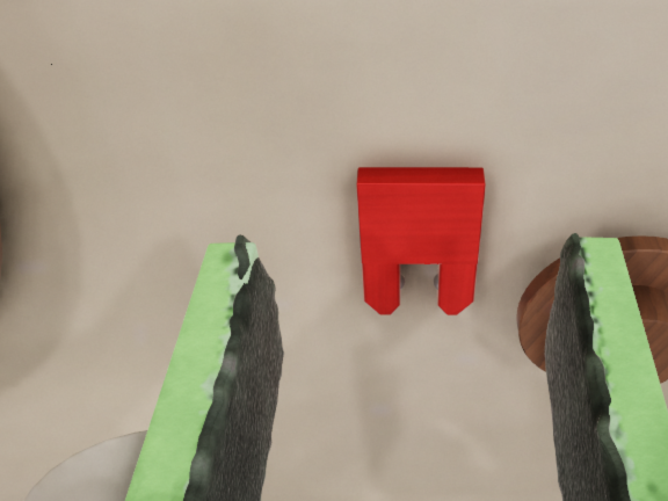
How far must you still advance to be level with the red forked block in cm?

2.6 cm

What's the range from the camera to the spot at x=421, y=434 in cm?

17.8 cm

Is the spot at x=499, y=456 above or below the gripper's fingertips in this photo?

Below

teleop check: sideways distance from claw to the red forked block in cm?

Left by 0.5 cm

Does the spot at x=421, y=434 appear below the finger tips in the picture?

Yes

